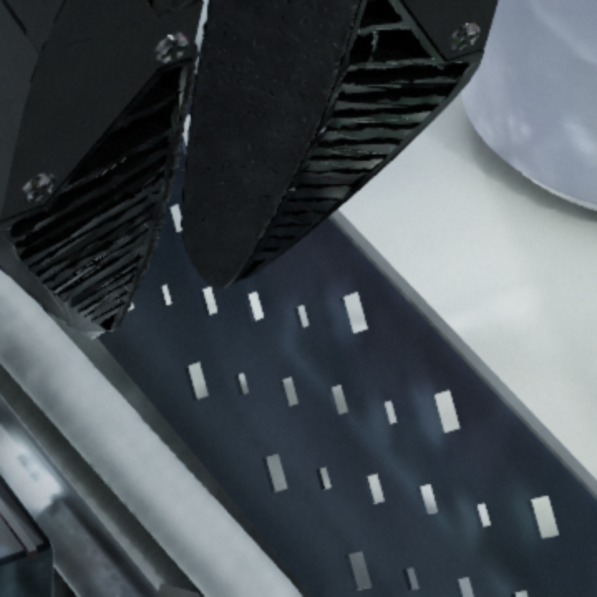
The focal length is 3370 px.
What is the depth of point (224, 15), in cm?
45.1
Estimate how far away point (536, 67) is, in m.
0.603
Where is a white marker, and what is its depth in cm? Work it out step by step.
Pixel: (181, 534)
Opposite edges: (96, 472), (148, 424)
Size in pixels = sqrt((148 - 96)^2 + (472 - 424)^2) = 71 px
True size: about 1.1 cm
Depth = focal length * true size / size in pixels = 3370 * 1.1 / 71 = 52.2 cm
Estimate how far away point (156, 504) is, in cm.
53.1
